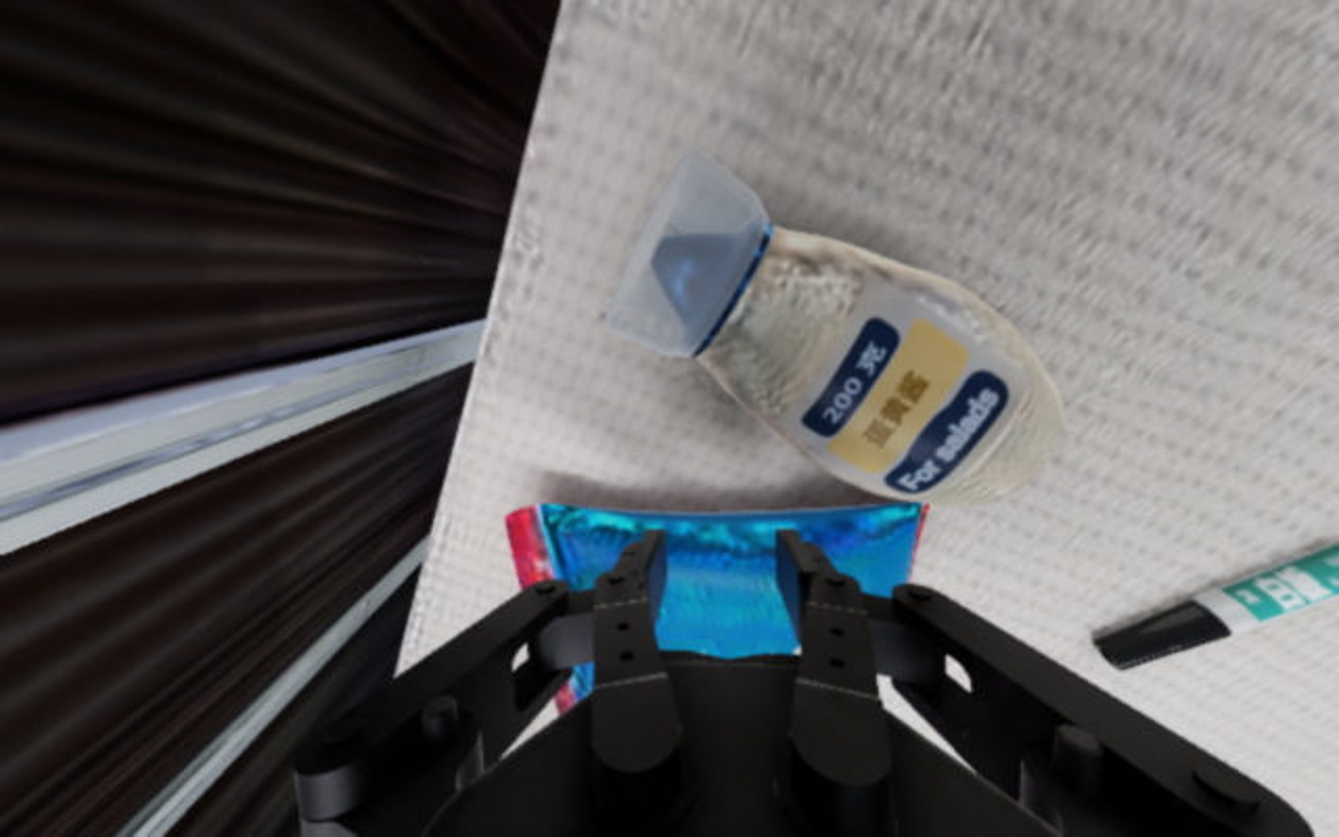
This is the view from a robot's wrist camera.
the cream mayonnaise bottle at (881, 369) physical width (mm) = 68
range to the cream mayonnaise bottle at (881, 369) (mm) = 117
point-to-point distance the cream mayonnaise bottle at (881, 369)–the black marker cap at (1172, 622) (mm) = 210
